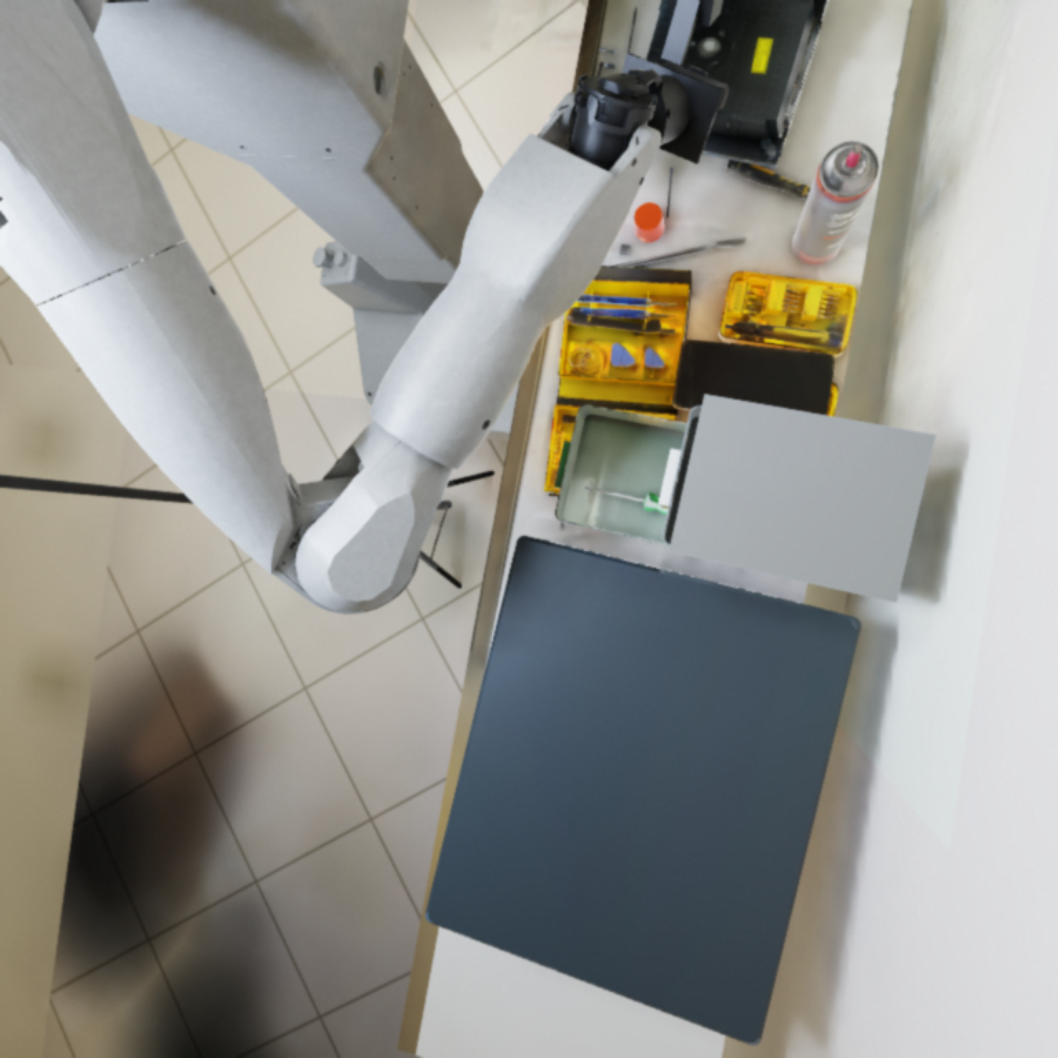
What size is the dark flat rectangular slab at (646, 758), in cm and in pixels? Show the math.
True size ~ 42.0 cm
Opposite edges: (591, 984), (691, 575)
Size in pixels = sqrt((691 - 591)**2 + (984 - 575)**2) = 421 px
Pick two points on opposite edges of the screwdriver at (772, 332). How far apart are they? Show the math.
True size ~ 12.9 cm
Opposite edges: (724, 326), (840, 341)
Size in pixels = sqrt((840 - 724)**2 + (341 - 326)**2) = 117 px
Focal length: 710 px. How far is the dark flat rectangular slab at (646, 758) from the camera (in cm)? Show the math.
Depth = focal length * true size / size in pixels = 710 * 42.0 / 421 = 70.8 cm
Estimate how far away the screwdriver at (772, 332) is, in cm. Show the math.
Depth = focal length * true size / size in pixels = 710 * 12.9 / 117 = 78.3 cm
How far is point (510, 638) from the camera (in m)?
0.742
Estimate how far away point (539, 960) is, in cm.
71.7
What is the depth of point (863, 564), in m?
0.583
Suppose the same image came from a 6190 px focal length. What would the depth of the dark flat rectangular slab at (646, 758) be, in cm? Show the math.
Depth = focal length * true size / size in pixels = 6190 * 42.0 / 421 = 617.5 cm
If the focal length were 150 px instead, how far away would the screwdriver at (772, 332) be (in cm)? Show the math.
Depth = focal length * true size / size in pixels = 150 * 12.9 / 117 = 16.5 cm
